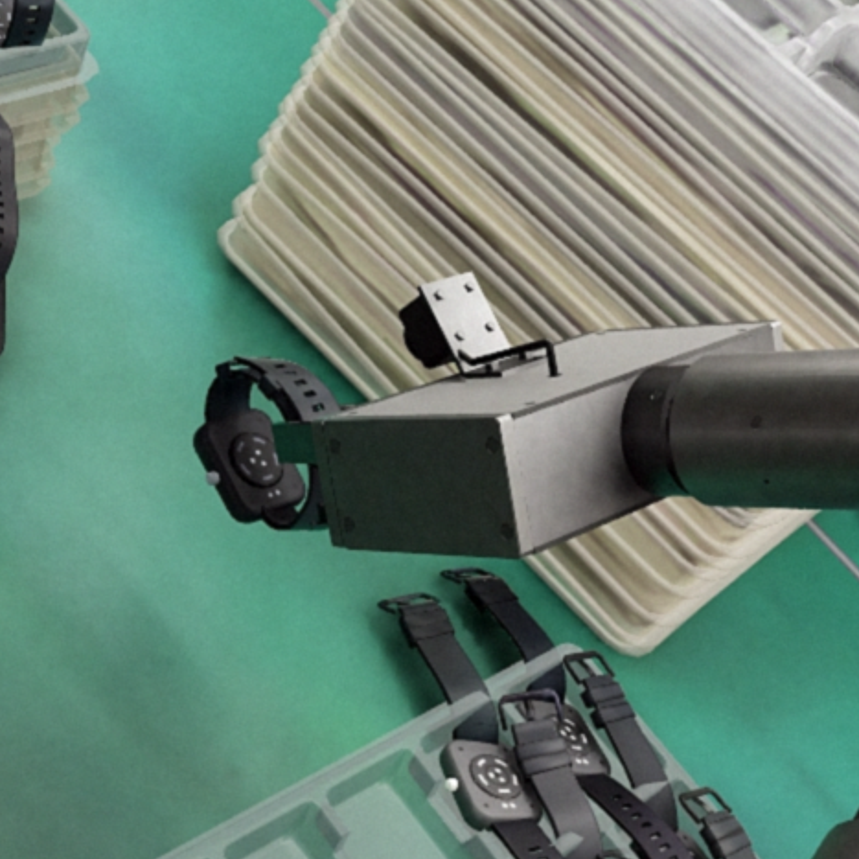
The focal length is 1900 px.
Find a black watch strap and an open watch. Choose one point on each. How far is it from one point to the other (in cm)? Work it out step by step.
Black watch strap: pixel (633, 758), depth ≈ 84.2 cm
Open watch: pixel (486, 764), depth ≈ 82.1 cm
Offset across the image ≈ 6.7 cm
Depth offset = 84.2 − 82.1 = 2.1 cm
Straight-line distance = √(offset across the image² + depth offset²) = √(6.7² + 2.1²) = 7.0 cm
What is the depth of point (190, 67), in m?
1.083
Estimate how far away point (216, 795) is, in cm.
77.3
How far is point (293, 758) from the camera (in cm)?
80.0
